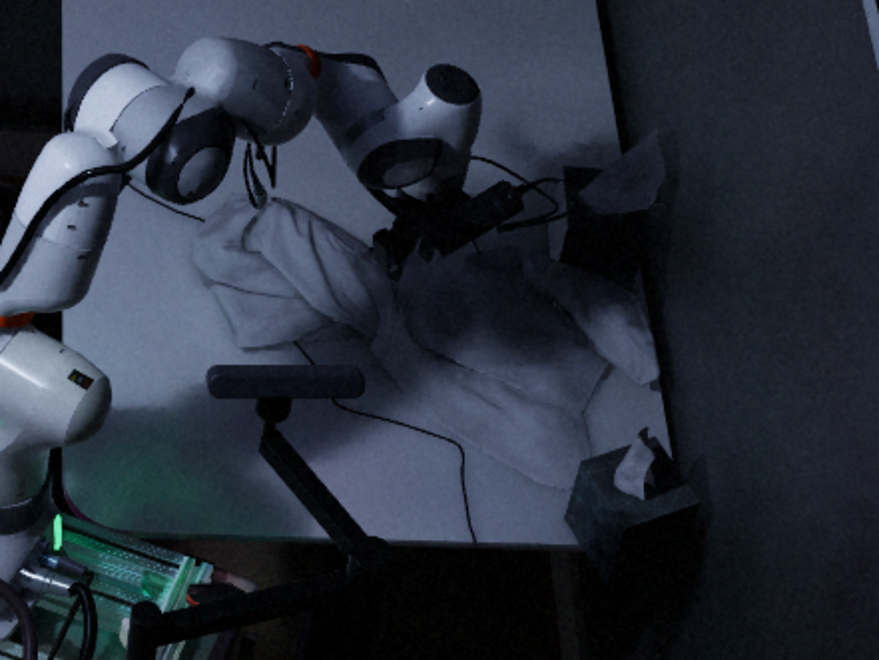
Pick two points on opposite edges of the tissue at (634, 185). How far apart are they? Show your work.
True size: about 10.6 cm
Edges: (600, 213), (663, 164)
Size in the image = sqrt((663 - 600)^2 + (213 - 164)^2) = 80 px
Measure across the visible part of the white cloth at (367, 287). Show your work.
True size: about 56.5 cm
Edges: (209, 216), (595, 390)
Size in the image = sqrt((595 - 209)^2 + (390 - 216)^2) = 423 px
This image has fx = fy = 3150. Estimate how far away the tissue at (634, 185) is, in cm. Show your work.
Distance from the camera = focal length * true size / size in the image = 3150 * 10.6 / 80 = 417.4 cm
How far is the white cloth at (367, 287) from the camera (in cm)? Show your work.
Distance from the camera = focal length * true size / size in the image = 3150 * 56.5 / 423 = 420.7 cm
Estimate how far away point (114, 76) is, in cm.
356.4
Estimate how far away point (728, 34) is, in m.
3.956
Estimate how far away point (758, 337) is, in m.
3.740
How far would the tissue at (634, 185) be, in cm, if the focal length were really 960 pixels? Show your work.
Distance from the camera = focal length * true size / size in the image = 960 * 10.6 / 80 = 127.2 cm
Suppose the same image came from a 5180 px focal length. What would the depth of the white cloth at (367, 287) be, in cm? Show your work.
Distance from the camera = focal length * true size / size in the image = 5180 * 56.5 / 423 = 691.9 cm
